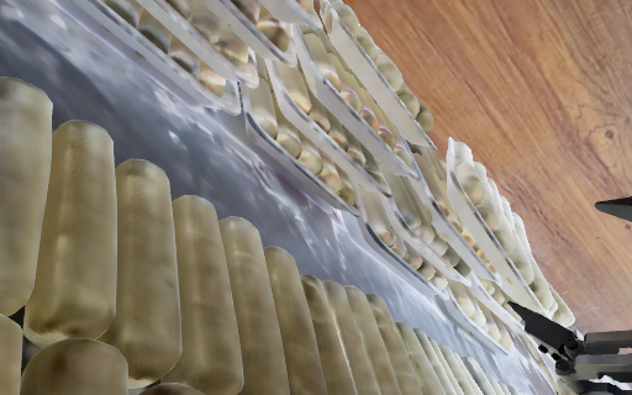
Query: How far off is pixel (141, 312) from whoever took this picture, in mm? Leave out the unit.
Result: 148
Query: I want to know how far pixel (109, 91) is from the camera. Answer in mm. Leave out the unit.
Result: 260
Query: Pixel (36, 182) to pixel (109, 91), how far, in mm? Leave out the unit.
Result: 126
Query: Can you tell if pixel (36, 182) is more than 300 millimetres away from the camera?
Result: nope
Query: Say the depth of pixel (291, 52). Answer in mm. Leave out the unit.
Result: 317
